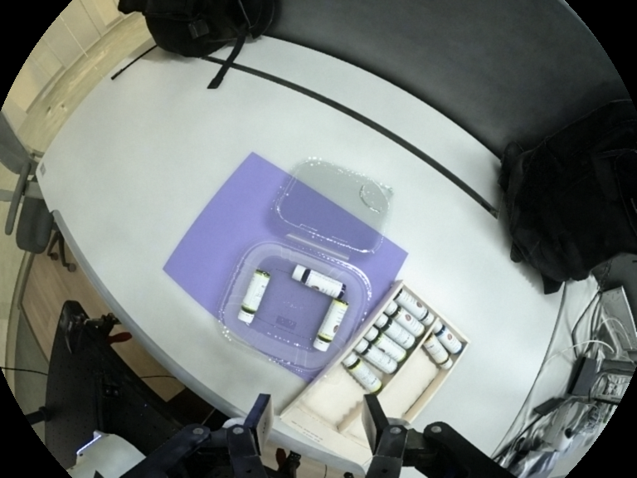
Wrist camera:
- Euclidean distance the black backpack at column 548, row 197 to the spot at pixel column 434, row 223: 26.8 cm
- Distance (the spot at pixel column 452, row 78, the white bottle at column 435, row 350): 53.4 cm
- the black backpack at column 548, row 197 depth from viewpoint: 30.4 cm
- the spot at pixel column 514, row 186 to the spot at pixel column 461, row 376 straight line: 39.6 cm
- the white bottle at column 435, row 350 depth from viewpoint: 31.6 cm
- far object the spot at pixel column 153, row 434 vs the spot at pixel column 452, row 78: The spot at pixel column 452, row 78
